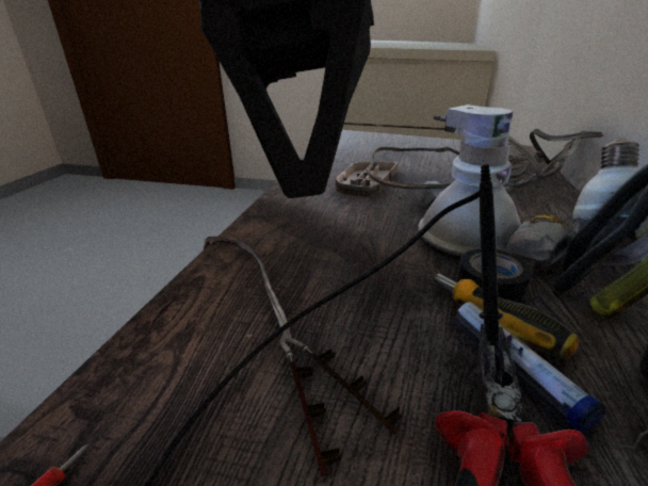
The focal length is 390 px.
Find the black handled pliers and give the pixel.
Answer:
(647,181)

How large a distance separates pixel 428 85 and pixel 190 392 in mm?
1171

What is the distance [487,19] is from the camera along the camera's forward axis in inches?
55.44

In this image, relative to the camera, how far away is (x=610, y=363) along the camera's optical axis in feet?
0.70

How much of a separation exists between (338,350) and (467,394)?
75 millimetres

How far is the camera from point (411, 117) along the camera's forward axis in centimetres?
122.1

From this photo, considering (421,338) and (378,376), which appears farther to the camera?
(421,338)

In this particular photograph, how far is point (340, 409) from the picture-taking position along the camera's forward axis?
0.19m

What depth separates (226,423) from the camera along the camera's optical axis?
0.19m

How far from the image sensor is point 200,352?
23.0cm

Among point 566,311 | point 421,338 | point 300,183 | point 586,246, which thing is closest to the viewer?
point 300,183

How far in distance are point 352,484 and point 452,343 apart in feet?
0.35

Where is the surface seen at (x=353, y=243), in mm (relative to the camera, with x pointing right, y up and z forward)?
(26, -1, 346)

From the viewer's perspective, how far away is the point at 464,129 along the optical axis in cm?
30.5

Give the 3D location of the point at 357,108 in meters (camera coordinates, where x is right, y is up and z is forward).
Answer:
(0.107, 0.420, 1.247)

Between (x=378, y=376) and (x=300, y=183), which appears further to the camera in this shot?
(x=378, y=376)

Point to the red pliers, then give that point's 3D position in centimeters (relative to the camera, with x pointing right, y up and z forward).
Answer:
(470, 439), at (5.8, -7.8, 14.9)

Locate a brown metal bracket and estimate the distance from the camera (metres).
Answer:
(330, 456), 0.168 metres

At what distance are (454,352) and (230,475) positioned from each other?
13.6 centimetres

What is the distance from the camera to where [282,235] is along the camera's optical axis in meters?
0.36
